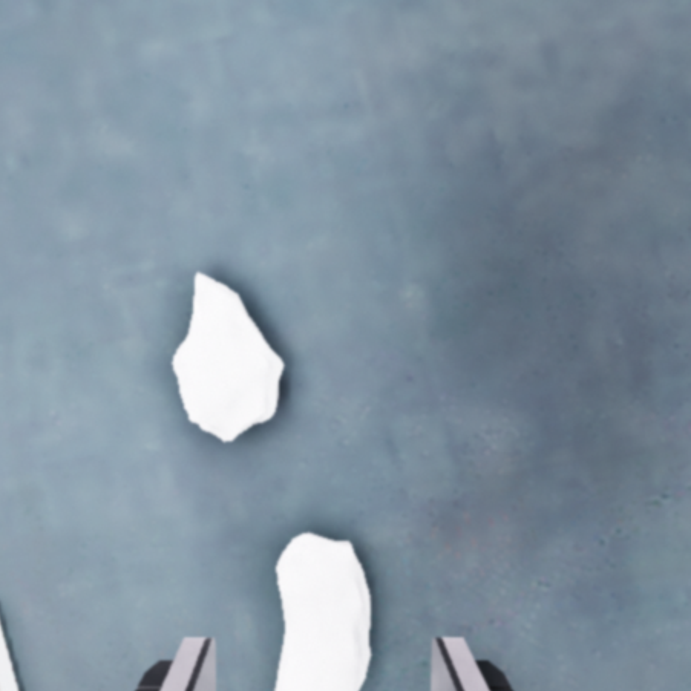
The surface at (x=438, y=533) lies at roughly 18.5 cm from the camera.
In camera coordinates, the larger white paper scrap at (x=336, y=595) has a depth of 16.9 cm.
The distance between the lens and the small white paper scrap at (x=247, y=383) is 16.7 cm.
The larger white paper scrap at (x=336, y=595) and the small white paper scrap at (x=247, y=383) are 6.4 cm apart.
